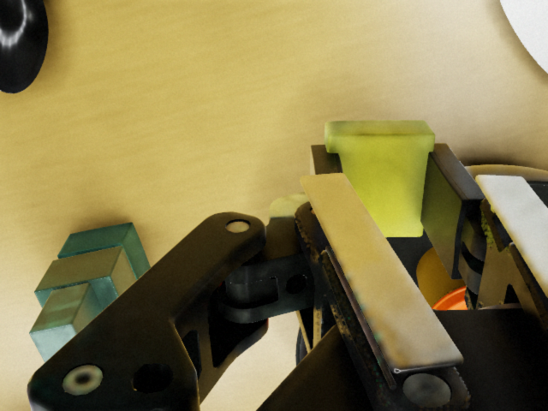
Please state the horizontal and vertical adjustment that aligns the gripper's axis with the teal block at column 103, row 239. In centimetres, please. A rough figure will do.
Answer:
left 11, then down 8
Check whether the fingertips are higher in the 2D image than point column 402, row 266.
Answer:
yes
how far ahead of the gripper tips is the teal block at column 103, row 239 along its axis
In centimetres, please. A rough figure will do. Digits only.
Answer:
10
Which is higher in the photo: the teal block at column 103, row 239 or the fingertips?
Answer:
the fingertips
